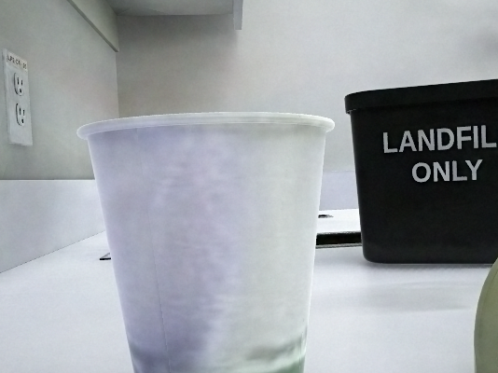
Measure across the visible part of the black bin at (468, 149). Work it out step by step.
Real size ≈ 16.5 cm
Edge pixels: (450, 83), (466, 263)
Apparent size = sqrt((466 - 450)^2 + (263 - 83)^2) = 181 px
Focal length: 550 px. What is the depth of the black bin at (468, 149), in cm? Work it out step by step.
Depth = focal length * real size / apparent size = 550 * 16.5 / 181 = 50.1 cm
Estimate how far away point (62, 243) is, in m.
0.795
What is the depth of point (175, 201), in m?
0.162
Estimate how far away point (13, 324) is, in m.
0.363
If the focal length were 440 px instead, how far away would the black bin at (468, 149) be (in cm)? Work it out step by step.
Depth = focal length * real size / apparent size = 440 * 16.5 / 181 = 40.1 cm
